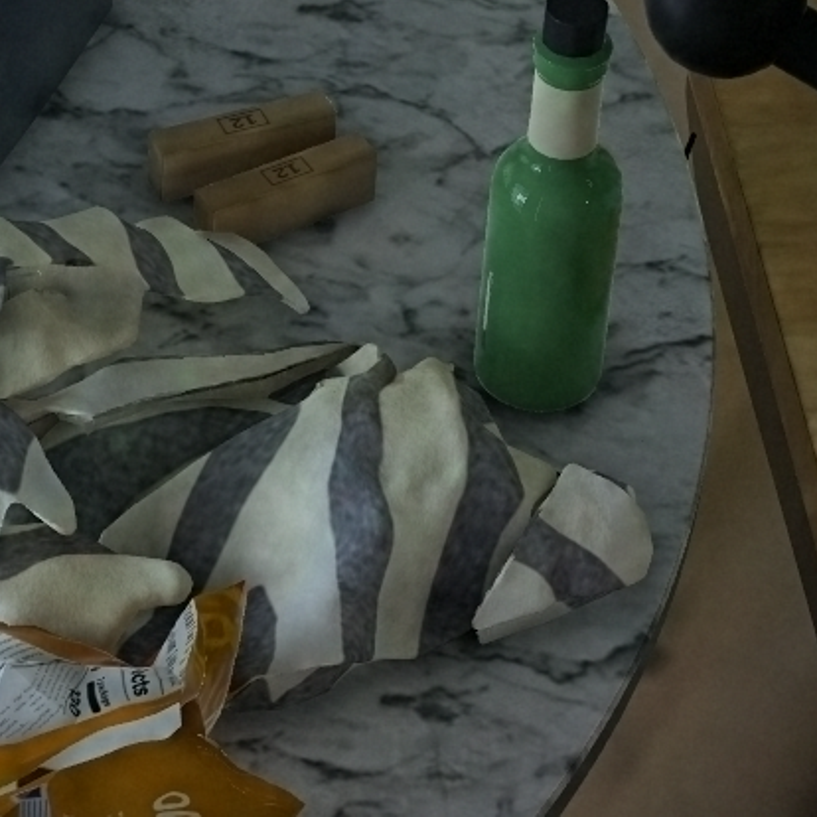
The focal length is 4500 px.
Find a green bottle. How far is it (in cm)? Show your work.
Pixel: (531, 368)
Endpoints: (487, 213), (619, 226)
Size in pixels = sqrt((619 - 487)^2 + (226 - 213)^2) = 133 px
True size ≈ 4.7 cm
Depth = focal length * true size / size in pixels = 4500 * 4.7 / 133 = 159.0 cm
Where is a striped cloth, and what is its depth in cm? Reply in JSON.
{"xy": [362, 468], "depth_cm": 157.5}
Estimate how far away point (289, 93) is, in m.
1.807
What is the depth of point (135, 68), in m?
1.818
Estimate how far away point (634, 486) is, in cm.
164.4
